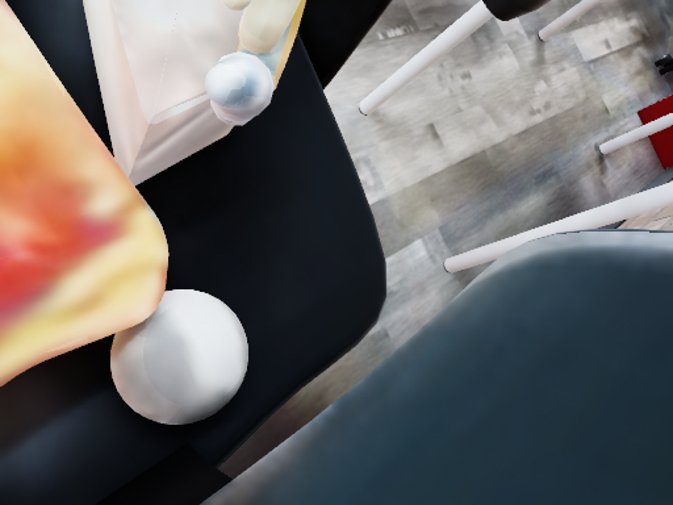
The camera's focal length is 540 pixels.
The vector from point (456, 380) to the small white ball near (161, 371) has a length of 141 mm.
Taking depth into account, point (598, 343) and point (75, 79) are 299 mm apart.
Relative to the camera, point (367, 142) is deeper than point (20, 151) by 792 mm.
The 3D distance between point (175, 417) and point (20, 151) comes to 144 mm.
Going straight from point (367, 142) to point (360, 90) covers 112 mm.
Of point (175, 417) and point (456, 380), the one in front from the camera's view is point (456, 380).
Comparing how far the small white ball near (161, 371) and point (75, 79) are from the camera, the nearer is the small white ball near (161, 371).
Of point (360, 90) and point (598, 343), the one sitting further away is point (360, 90).
